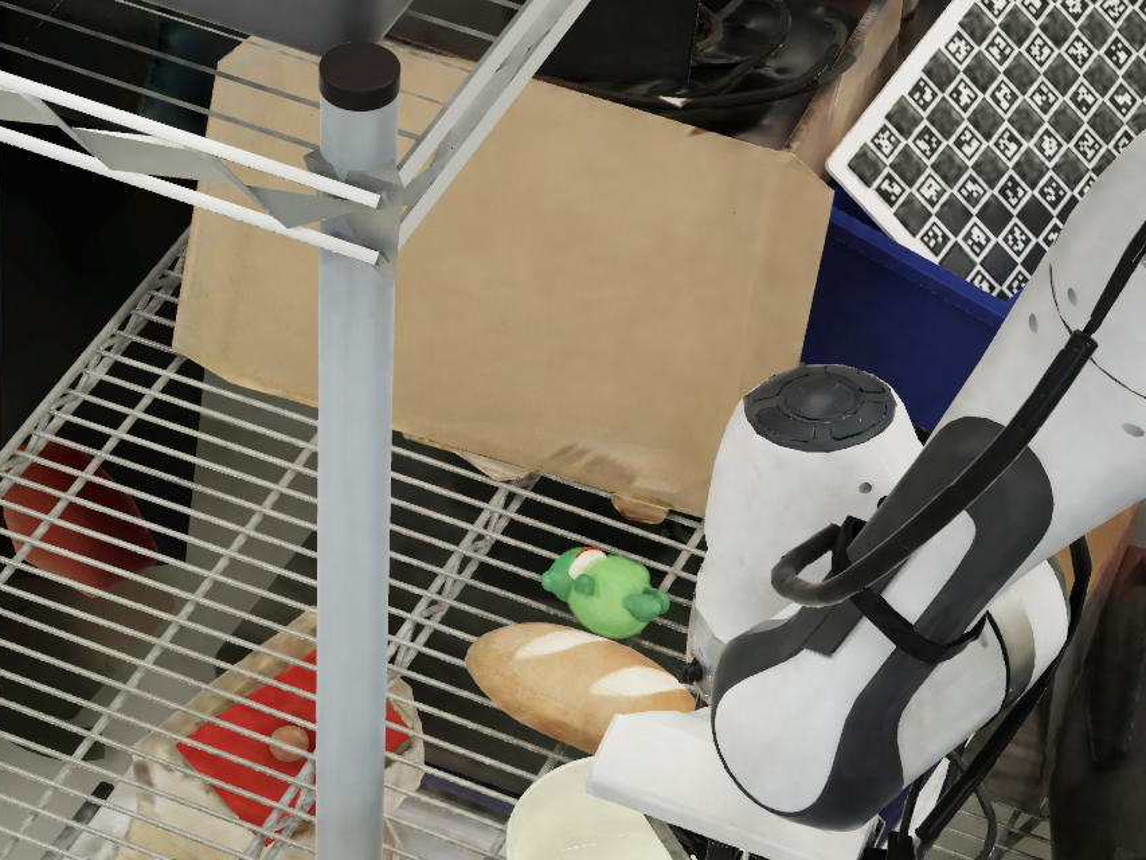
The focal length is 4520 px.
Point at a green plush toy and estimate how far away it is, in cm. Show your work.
Position in the image: (615, 593)
Edge pixels: (567, 551), (645, 626)
Apparent size = √((645 − 567)² + (626 − 551)²) = 108 px
True size ≈ 6.2 cm
Depth = focal length × true size ÷ apparent size = 4520 × 6.2 ÷ 108 = 259.5 cm
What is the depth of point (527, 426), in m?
2.577
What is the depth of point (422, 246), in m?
2.574
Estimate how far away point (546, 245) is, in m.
2.547
